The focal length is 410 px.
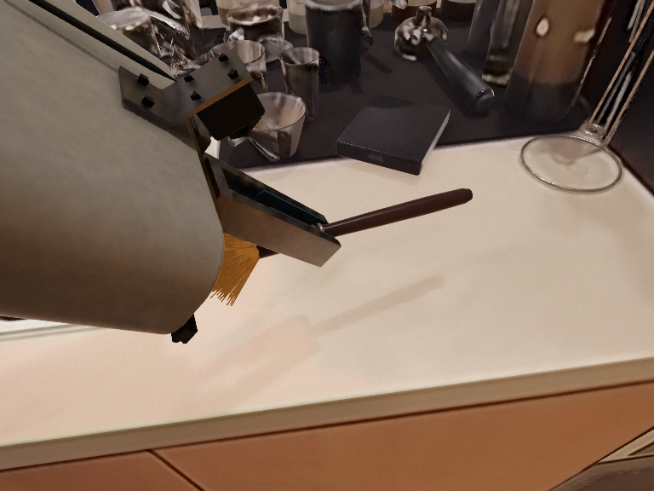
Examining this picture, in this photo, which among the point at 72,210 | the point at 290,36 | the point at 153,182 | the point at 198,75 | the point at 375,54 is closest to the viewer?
the point at 72,210

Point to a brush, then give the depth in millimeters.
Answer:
(333, 228), 244 millimeters

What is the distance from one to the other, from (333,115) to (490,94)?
6.64 inches

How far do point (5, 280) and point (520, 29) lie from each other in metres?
0.50

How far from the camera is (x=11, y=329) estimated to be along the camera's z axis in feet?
0.97

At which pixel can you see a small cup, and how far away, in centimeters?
[306, 85], 42.2 centimeters

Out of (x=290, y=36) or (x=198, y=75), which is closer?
(x=198, y=75)

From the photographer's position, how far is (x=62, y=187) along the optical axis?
9.4cm

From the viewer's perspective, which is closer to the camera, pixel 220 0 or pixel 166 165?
pixel 166 165

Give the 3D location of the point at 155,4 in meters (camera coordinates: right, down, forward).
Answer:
(-0.209, -0.293, 0.496)

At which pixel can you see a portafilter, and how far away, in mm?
(419,44), 528 mm

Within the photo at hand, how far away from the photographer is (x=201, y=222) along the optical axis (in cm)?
12.4

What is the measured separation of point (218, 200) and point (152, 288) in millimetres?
53

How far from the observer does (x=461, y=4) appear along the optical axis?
0.60 m

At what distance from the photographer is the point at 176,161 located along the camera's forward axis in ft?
0.46

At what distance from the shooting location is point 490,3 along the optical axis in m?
0.49

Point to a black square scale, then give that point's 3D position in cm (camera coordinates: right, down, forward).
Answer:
(397, 140), at (6.8, -10.2, 39.5)

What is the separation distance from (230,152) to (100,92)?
29.3 cm

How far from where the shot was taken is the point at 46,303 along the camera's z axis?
0.10m

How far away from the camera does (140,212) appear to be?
10.7cm

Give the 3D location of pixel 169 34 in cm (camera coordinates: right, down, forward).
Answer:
(-17.7, -23.7, 45.8)
